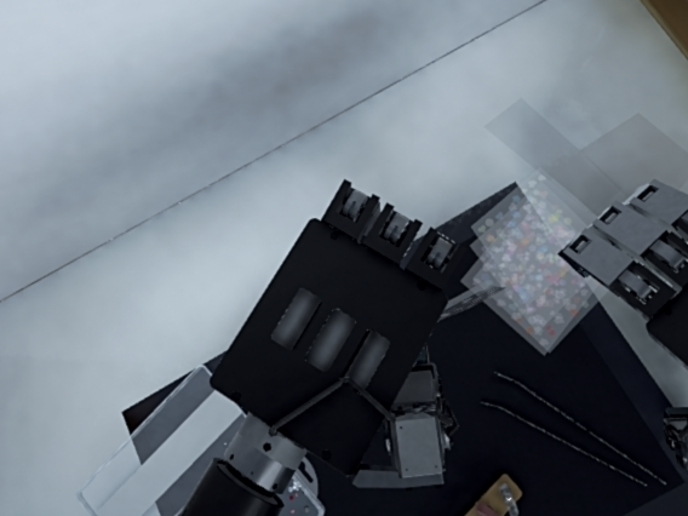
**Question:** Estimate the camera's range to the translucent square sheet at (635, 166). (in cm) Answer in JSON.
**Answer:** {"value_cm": 62}

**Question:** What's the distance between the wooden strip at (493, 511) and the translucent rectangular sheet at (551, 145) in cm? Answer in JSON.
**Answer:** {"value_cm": 34}

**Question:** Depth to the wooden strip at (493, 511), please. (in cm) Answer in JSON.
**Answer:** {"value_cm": 57}

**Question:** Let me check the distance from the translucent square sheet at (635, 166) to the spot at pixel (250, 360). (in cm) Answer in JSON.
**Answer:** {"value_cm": 43}

